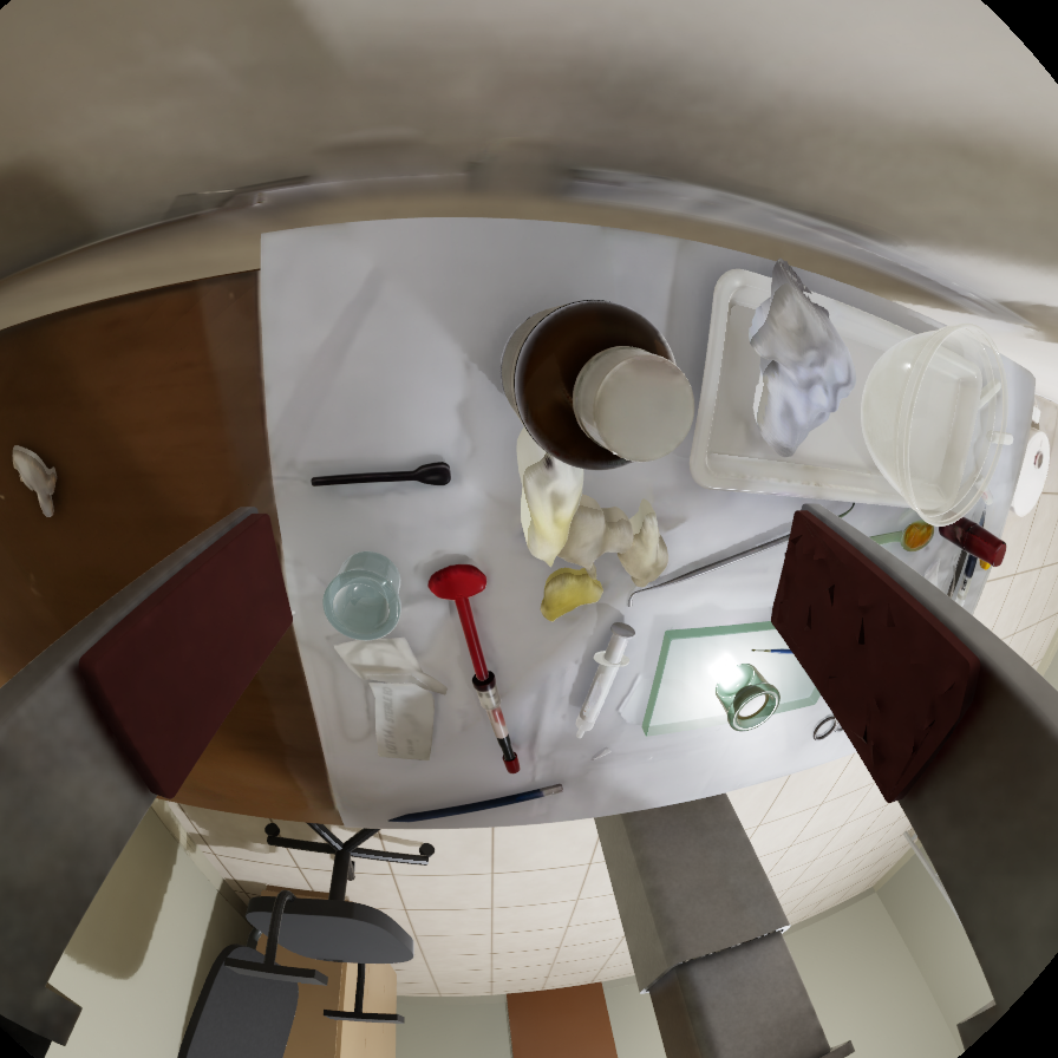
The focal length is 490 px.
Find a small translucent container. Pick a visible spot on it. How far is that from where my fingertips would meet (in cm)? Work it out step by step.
Where the fingertips would meet: pixel (530, 573), depth ≈ 7.6 cm
Small translucent container: pixel (369, 600), depth ≈ 23.1 cm
Ahead = object depth − fingertip depth = 23.1 − 7.6 = 15.5 cm
Right of the fingertips ≈ -6.7 cm
Down from the fingertips ≈ 3.1 cm
Distance = √(ahead² + right² + down²) = √(15.5² + (-6.7)² + 3.1²) = 17.2 cm
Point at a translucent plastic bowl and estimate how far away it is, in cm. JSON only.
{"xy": [938, 470], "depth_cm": 21.0}
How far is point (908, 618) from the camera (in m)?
0.04
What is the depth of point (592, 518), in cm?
21.8
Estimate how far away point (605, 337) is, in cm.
12.7
